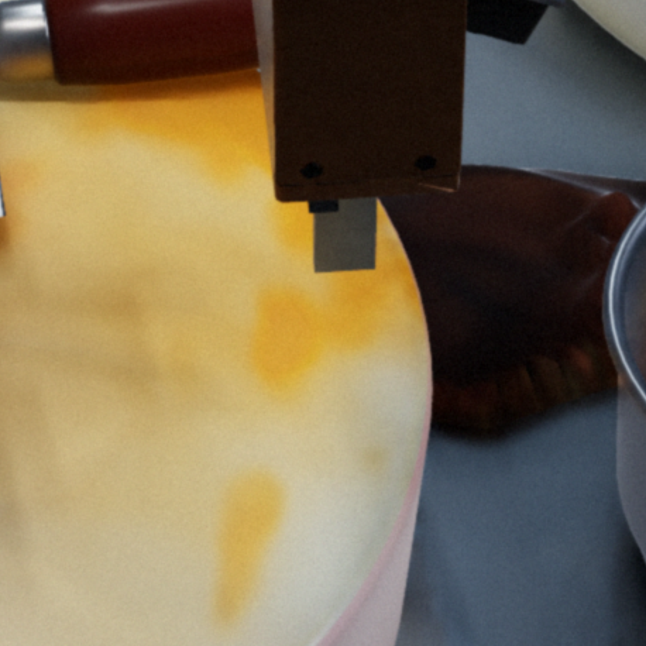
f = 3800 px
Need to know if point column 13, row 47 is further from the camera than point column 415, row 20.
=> yep
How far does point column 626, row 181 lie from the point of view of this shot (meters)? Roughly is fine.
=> 1.19
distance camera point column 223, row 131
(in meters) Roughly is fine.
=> 1.10
